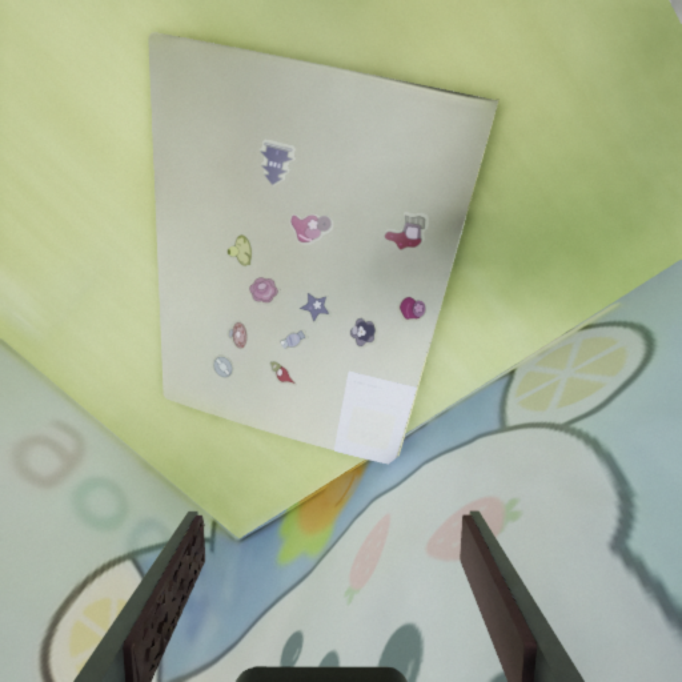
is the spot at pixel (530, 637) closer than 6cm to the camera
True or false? false
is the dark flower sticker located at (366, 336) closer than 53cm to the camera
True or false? true
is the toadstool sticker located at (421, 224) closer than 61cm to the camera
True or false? true
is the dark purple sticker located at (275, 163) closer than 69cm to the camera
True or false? true
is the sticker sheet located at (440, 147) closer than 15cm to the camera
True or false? false
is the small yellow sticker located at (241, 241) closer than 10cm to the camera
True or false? false
